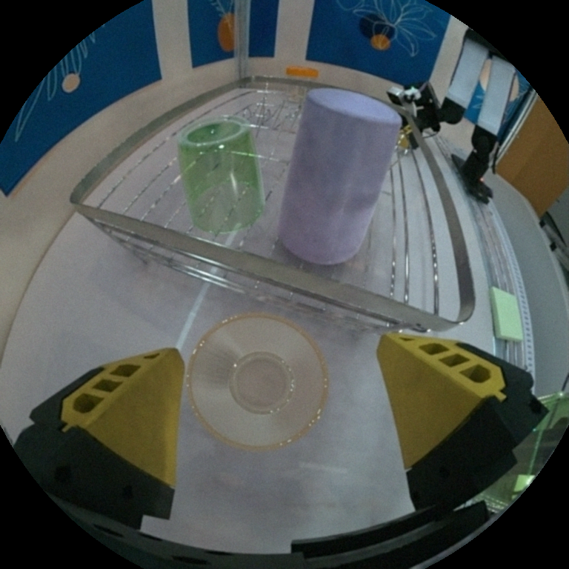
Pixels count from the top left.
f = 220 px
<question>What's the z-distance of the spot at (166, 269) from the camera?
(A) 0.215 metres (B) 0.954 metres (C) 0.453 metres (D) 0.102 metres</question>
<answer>(A)</answer>
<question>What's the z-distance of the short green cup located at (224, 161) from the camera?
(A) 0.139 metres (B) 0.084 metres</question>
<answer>(A)</answer>
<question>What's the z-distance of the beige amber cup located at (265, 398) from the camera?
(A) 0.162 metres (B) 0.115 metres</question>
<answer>(A)</answer>
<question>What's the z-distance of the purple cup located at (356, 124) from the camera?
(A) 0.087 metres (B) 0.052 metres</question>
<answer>(A)</answer>
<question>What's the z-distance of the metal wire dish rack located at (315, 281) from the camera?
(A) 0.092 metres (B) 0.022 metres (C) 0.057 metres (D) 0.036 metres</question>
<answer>(A)</answer>
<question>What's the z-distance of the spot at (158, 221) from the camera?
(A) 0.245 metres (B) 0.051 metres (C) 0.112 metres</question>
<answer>(A)</answer>
